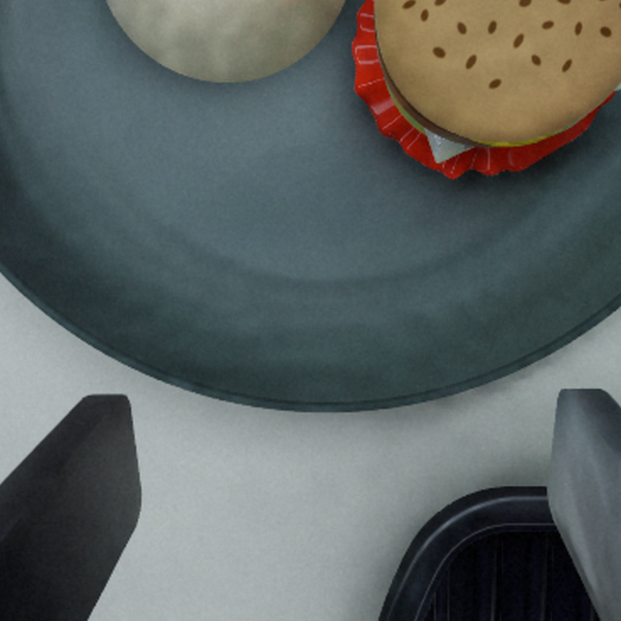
Question: Of the toy hamburger near (490, 44) and the spot at pixel (490, 187), which has the smaller depth?
Answer: toy hamburger near (490, 44)

Question: Of the spot at pixel (616, 421) and the spot at pixel (128, 150), which has the smaller depth?
Answer: spot at pixel (616, 421)

Question: Of the spot at pixel (12, 276) and the spot at pixel (270, 455), which has the smaller depth?
Answer: spot at pixel (12, 276)

Question: Report the depth value at the spot at pixel (340, 9). (Unit: m) Leave out the unit.
Answer: 0.182

Question: Range to the spot at pixel (443, 280) (m)? Leave out the unit.
Answer: 0.189

Question: What's the as-the-crow-flies distance from the toy hamburger near (490, 44) to the spot at pixel (616, 421) (m)? Leave out the unit.
Answer: 0.087

